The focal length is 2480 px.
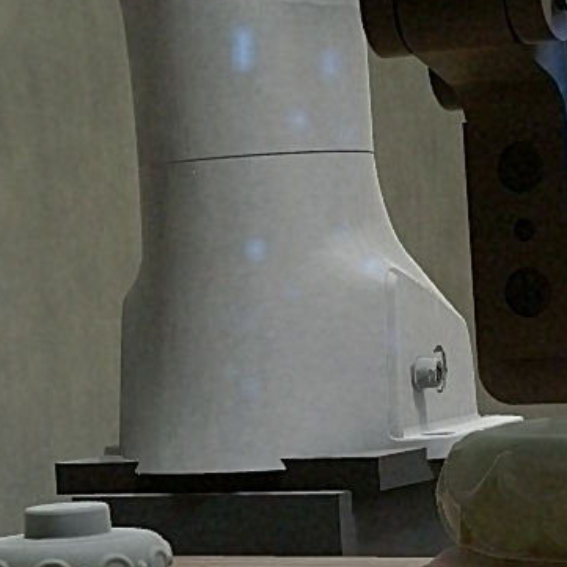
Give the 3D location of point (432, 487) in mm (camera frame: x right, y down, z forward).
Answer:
(69, 94, 1142)

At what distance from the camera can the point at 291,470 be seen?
3.564ft

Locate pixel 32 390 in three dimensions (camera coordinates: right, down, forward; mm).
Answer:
(-188, 80, 1850)

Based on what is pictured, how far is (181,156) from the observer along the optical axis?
111.5 cm

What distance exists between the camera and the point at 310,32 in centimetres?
111.2

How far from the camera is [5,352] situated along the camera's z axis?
71.87 inches

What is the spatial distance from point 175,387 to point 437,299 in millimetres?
147

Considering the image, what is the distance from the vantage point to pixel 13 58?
1.859 m

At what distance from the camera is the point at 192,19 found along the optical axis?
110.9cm

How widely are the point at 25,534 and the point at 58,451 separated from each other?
1139mm

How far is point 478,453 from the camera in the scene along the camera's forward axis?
0.343 m

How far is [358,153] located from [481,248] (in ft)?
2.668

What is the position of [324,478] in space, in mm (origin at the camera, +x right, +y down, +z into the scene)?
(18, 85, 1078)

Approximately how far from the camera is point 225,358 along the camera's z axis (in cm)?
110.2

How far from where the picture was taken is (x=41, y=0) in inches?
74.62
